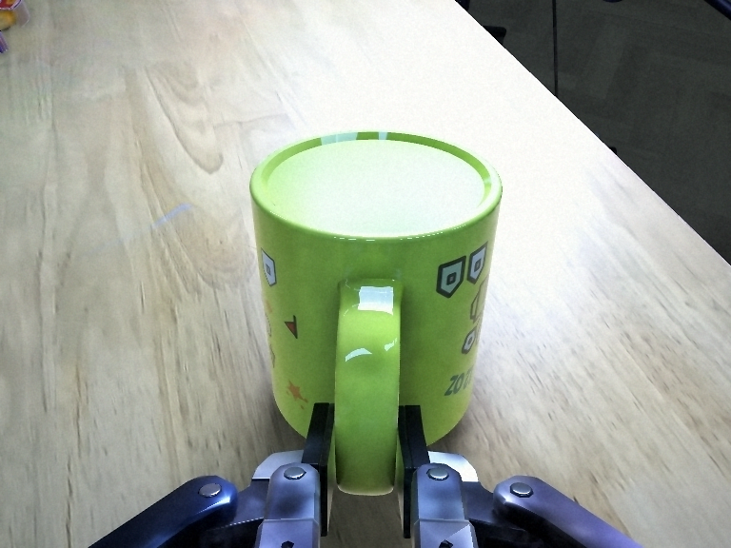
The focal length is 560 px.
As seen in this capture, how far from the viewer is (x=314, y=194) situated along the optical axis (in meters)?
0.181

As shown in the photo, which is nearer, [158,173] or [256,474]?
[256,474]

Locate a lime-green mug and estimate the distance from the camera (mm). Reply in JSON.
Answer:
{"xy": [412, 220], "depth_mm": 168}

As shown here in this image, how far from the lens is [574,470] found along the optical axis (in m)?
0.230

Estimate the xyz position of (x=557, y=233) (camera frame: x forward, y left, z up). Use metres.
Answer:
(0.317, -0.109, 0.023)

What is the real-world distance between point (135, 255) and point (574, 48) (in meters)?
1.838

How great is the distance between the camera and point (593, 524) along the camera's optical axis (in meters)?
0.116

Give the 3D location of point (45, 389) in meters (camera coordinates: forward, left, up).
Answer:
(0.251, 0.143, -0.052)

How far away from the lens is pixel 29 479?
225 millimetres

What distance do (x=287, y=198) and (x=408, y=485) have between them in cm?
9.3

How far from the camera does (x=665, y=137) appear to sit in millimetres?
1499

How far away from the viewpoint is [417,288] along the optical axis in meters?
0.166

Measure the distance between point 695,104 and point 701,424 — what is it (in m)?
1.669

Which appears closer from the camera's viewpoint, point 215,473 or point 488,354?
point 215,473

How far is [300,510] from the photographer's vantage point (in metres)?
0.120

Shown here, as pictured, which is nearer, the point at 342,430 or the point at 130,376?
the point at 342,430

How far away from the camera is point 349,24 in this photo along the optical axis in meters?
0.474

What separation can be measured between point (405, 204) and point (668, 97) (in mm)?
1755
